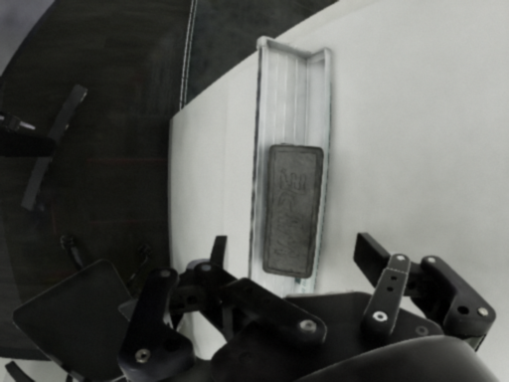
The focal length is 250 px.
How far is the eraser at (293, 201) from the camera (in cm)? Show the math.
Physical size ~ 12.4 cm
Endpoints: (289, 276), (297, 145)
Size in the image = sqrt((297 - 289)**2 + (276 - 145)**2) = 131 px
Depth = focal length * physical size / size in the image = 250 * 12.4 / 131 = 23.7 cm
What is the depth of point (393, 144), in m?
0.178
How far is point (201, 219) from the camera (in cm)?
71.9
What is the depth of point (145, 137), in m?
1.178
